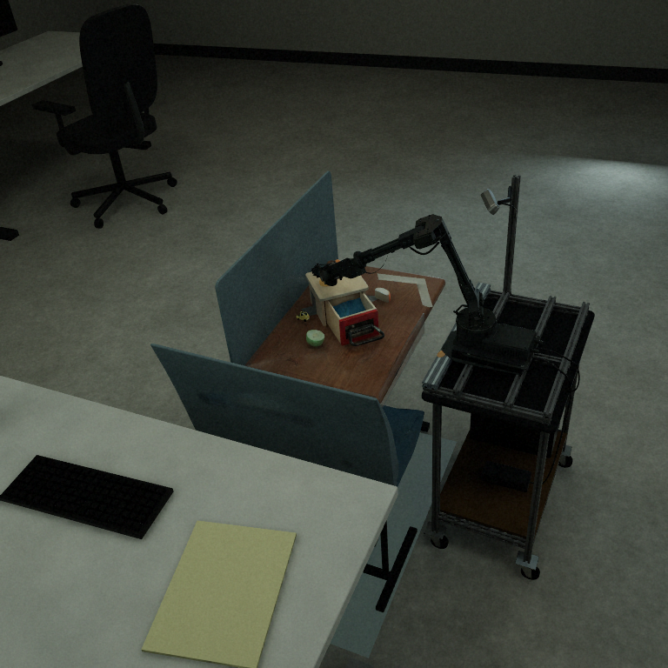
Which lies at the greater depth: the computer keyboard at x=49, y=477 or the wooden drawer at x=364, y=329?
The farther one is the wooden drawer.
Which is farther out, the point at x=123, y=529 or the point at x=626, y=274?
The point at x=626, y=274 is further away.
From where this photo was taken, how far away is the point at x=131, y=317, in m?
Roughly 3.36 m.
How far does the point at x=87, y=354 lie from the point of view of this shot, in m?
Roughly 3.16 m from the viewpoint.
